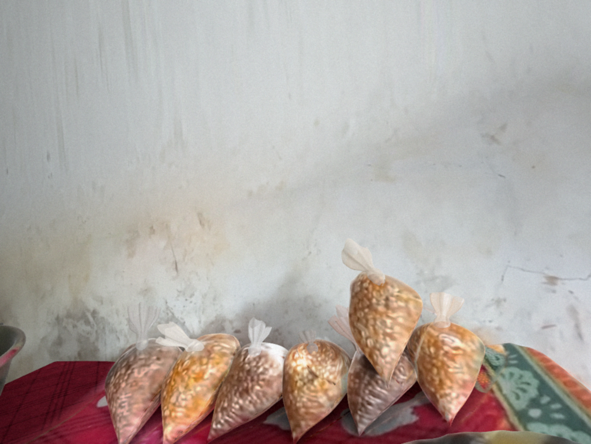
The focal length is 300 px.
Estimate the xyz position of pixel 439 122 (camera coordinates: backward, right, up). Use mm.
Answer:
(-502, 243, 167)

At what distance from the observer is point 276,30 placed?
2.000ft

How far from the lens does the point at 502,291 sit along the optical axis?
47.1 cm

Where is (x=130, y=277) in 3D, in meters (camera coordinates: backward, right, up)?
(-0.773, -0.430, -0.145)

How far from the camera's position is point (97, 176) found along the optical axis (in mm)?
811

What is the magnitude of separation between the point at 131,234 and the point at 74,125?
0.371 metres

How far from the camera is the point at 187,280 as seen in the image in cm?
70.4

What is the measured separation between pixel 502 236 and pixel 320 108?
38.4 centimetres

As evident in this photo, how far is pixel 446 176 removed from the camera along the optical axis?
1.636ft

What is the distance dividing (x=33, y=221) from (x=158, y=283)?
524mm

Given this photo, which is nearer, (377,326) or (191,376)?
(377,326)

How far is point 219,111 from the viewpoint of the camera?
26.12 inches

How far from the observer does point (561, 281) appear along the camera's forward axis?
0.444 meters

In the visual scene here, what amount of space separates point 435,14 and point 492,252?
407mm

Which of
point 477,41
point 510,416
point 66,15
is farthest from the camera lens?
point 66,15

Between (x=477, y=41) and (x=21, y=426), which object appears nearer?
(x=21, y=426)

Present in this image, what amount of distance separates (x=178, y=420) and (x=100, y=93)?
0.842 m

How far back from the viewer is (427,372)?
0.932 feet

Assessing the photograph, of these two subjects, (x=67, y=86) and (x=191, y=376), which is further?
(x=67, y=86)

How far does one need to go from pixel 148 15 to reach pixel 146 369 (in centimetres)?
80.7

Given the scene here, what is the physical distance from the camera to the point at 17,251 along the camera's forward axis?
0.953 metres

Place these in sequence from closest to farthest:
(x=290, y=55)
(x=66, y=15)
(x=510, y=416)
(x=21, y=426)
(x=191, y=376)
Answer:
(x=510, y=416)
(x=191, y=376)
(x=21, y=426)
(x=290, y=55)
(x=66, y=15)

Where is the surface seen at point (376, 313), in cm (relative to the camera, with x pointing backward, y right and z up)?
(-27.9, 7.5, -8.6)
